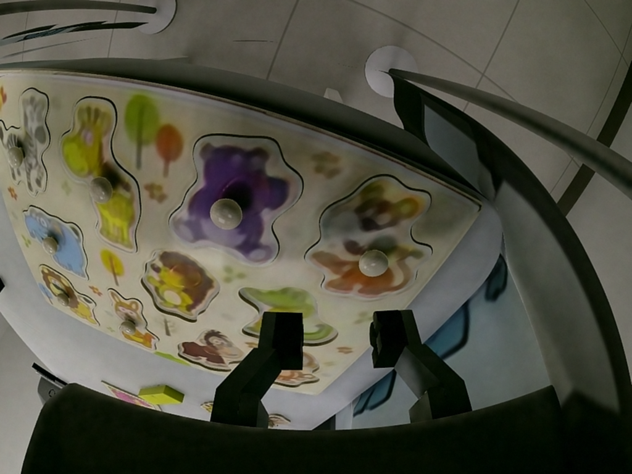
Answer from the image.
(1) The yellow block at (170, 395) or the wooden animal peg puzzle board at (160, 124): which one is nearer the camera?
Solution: The wooden animal peg puzzle board is closer to the camera.
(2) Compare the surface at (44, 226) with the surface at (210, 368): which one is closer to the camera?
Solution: It's the surface at (44, 226).
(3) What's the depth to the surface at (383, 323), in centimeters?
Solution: Its depth is about 9.3cm.
